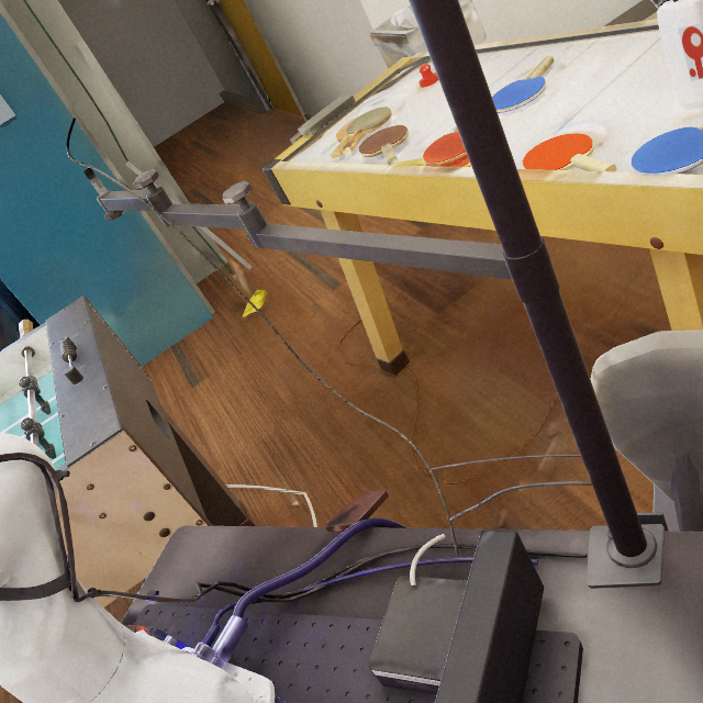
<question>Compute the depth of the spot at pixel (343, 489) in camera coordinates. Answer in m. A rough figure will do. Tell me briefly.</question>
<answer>The camera is 2.2m from the spot at pixel (343, 489).</answer>
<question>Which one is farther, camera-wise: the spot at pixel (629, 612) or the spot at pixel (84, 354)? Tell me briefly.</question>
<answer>The spot at pixel (84, 354), by depth.</answer>
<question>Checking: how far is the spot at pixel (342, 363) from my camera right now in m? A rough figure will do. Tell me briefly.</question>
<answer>Its depth is about 2.7m.</answer>
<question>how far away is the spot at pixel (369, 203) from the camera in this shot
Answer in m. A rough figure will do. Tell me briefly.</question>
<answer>Around 2.1m.</answer>
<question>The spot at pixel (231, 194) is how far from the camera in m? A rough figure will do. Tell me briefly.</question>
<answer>Estimated at 0.8m.</answer>
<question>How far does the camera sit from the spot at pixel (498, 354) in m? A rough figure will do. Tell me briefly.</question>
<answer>The camera is 2.4m from the spot at pixel (498, 354).</answer>
